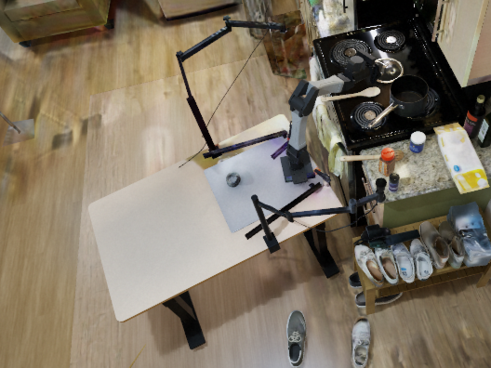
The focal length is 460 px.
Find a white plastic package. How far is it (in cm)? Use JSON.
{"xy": [462, 166], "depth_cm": 202.5}
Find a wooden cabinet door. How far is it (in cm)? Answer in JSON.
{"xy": [467, 23], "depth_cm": 143.3}
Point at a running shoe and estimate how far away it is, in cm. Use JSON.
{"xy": [360, 350], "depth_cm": 247.7}
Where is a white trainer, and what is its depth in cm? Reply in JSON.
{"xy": [423, 274], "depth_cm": 223.2}
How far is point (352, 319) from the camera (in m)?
2.608
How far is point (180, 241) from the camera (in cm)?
206.8
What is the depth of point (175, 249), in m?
2.048
